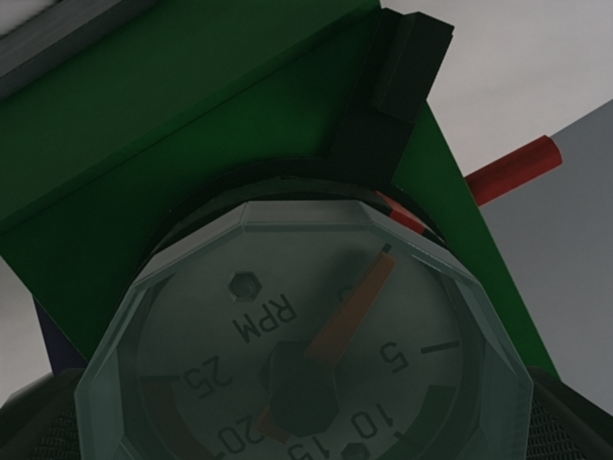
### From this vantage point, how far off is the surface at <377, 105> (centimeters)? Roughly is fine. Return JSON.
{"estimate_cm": 13}

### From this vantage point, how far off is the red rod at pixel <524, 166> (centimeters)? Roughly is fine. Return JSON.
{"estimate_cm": 17}

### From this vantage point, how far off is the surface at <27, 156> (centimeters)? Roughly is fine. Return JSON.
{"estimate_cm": 14}

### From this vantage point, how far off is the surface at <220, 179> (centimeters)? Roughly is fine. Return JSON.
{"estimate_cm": 14}

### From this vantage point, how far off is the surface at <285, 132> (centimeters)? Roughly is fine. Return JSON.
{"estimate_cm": 14}

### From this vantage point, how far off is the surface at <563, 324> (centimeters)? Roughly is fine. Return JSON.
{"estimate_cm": 47}

